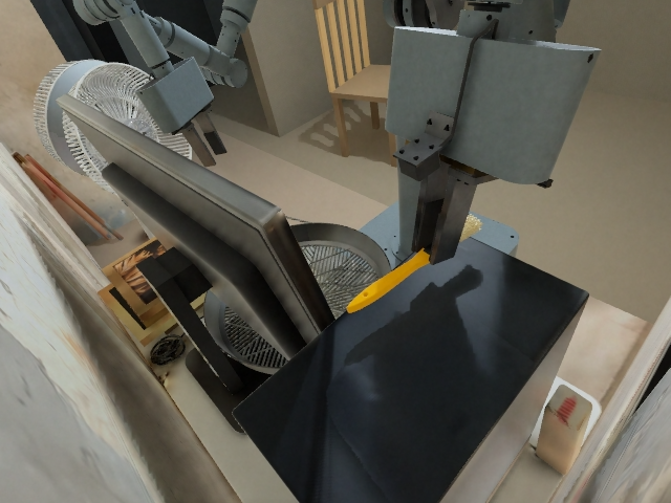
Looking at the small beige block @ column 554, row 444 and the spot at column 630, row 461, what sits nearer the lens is the spot at column 630, row 461.
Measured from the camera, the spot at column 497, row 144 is 10.5 inches away.
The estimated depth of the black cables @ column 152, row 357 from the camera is 30.7 inches.
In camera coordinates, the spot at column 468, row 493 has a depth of 13.3 inches.
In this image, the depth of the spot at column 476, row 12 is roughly 10.2 inches.
